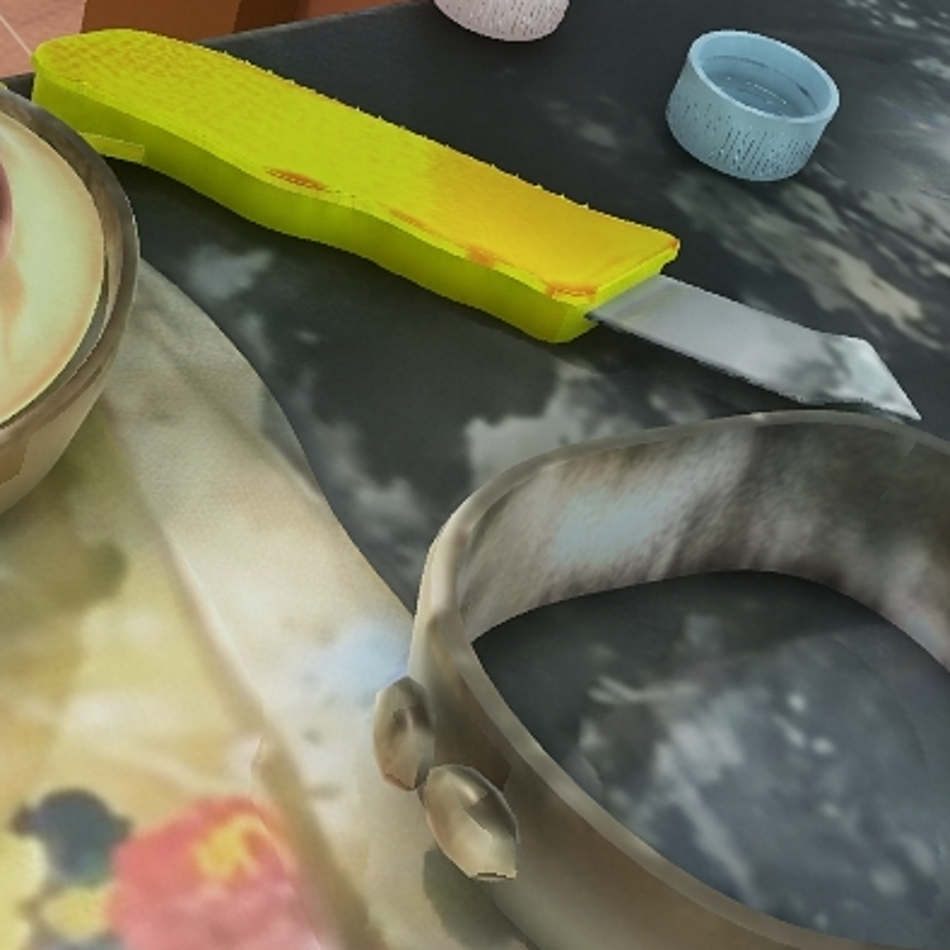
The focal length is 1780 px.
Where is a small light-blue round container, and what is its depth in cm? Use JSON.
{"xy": [746, 78], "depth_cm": 37.9}
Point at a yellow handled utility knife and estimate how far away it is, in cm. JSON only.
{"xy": [432, 230], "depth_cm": 30.9}
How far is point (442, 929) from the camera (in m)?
0.223
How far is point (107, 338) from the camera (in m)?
0.256
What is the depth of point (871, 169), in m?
0.376
